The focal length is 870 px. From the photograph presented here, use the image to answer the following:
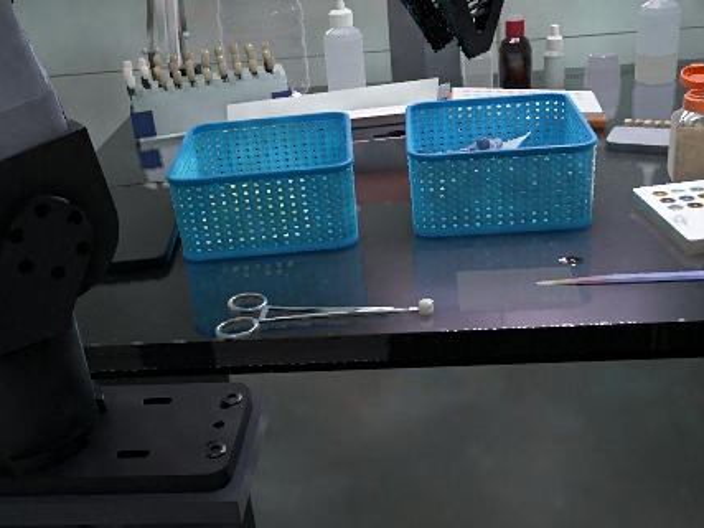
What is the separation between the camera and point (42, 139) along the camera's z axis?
1.102 feet

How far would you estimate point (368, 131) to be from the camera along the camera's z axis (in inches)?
30.06

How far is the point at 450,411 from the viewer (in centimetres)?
128.1

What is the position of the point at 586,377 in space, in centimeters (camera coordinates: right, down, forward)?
(33.4, 16.1, 124.0)

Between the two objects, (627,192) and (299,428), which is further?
(299,428)

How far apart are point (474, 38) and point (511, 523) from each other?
1.051 metres

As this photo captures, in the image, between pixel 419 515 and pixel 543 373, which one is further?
pixel 419 515

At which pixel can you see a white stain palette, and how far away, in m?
(699, 203), 0.601 m

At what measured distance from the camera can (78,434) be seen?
1.264ft

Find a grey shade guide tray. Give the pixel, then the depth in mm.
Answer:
[617, 137], 741 mm

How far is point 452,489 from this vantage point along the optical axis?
4.414 ft

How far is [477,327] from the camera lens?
1.630 ft

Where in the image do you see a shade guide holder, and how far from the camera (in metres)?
(164, 106), 0.876 metres

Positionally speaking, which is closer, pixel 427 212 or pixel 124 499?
pixel 124 499

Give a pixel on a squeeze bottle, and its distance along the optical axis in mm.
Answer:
(648, 56), 898 mm

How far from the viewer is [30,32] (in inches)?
42.16

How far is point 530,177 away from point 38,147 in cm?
35.1

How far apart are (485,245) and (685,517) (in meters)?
0.946

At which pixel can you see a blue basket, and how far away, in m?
(330, 230), 0.602 m

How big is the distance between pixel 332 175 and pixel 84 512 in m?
0.287

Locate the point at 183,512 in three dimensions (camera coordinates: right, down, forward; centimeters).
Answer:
(-7.2, 10.6, 37.0)

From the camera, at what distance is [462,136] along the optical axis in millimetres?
711
